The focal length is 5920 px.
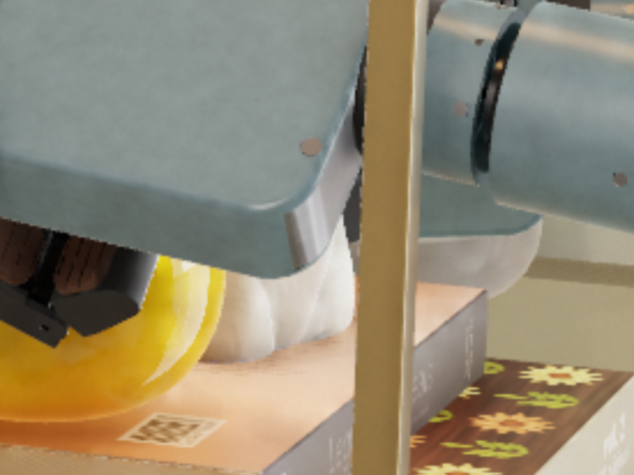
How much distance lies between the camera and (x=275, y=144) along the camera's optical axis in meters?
1.348

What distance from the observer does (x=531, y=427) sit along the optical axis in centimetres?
163.5

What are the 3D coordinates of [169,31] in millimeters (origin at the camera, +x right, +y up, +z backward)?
(-34, 48, -1369)

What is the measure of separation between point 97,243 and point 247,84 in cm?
8.0

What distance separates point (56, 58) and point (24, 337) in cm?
13.3

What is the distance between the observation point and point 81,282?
141.3cm

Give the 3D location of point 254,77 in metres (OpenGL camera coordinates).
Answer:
(-0.014, 0.037, -1.359)

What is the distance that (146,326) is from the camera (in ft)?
4.890

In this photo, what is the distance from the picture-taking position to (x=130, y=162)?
1.349 meters

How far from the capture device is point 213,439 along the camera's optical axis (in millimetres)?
1503

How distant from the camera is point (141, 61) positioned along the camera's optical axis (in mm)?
1365

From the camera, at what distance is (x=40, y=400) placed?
149.4cm

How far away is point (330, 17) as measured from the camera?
1.366 meters

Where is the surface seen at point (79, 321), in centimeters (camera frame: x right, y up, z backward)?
(-5.7, -2.0, -142.6)
